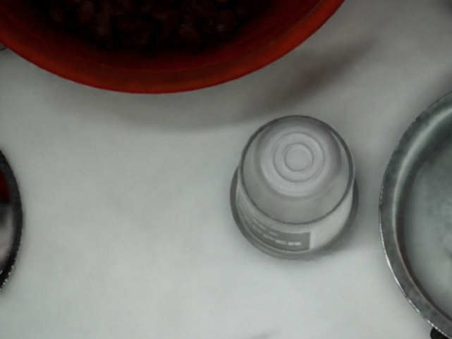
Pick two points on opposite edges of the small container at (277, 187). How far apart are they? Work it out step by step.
Physical size ~ 4.6 cm
Edge pixels: (230, 187), (358, 187)
Size in the image = 358 - 230 = 128 px
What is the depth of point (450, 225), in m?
0.72
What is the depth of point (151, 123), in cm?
72.6
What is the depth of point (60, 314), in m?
0.71
